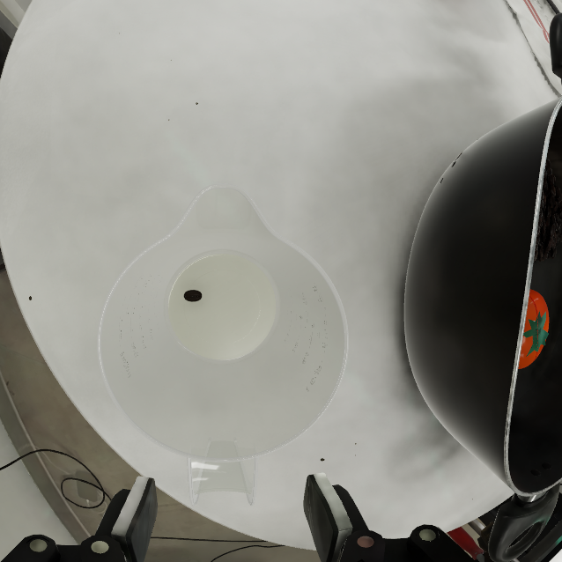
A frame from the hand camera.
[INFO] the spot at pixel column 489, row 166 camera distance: 4.9 in
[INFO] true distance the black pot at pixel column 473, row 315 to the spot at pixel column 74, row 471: 52.7 in
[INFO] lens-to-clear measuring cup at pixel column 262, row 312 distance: 7.1 in
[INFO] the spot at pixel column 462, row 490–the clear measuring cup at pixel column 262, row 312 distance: 11.7 in
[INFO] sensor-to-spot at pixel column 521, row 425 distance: 7.9 in
